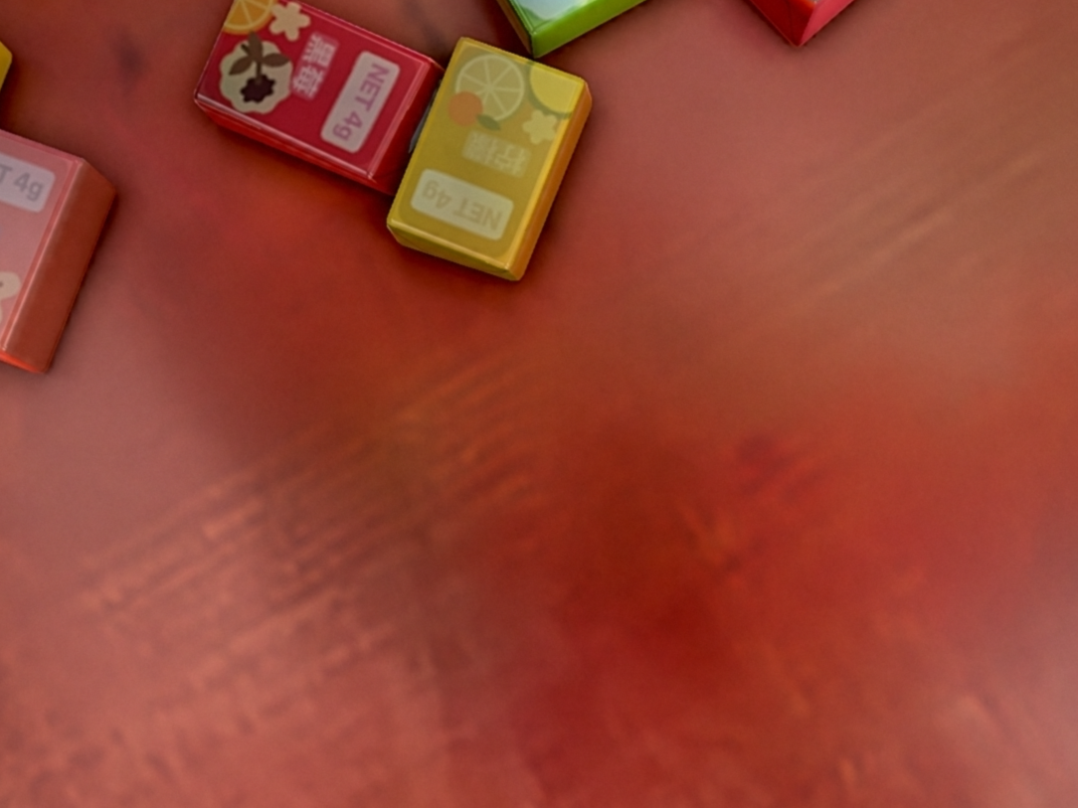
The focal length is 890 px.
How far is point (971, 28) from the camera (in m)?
0.113
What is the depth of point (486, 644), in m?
0.109
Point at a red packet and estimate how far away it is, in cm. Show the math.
Location: (350, 81)
Edge pixels: (290, 153), (347, 22)
Size in pixels = √((347 − 290)² + (153 − 22)²) = 143 px
True size ≈ 1.7 cm
Distance from the camera = focal length × true size ÷ size in pixels = 890 × 1.7 ÷ 143 = 10.6 cm
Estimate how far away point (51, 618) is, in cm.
11.1
